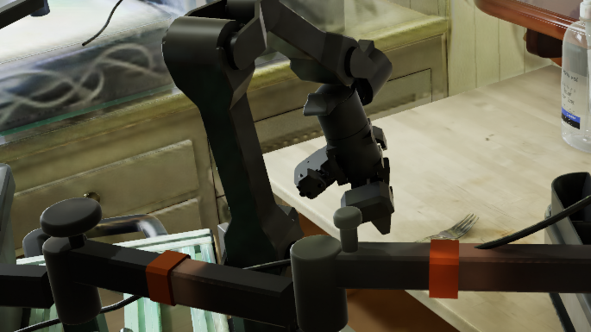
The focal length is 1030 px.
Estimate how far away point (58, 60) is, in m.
1.931
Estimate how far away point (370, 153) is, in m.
1.265
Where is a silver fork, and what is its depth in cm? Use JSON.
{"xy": [455, 232], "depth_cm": 140.8}
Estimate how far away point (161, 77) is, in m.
2.060
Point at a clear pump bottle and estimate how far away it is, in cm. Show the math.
Pixel: (587, 87)
Edge pixels: (589, 18), (589, 152)
Apparent size = 152 - 18 = 134 px
Physical size: about 20.7 cm
Distance from the camera = focal length * physical size / apparent size = 1030 * 20.7 / 134 = 159.1 cm
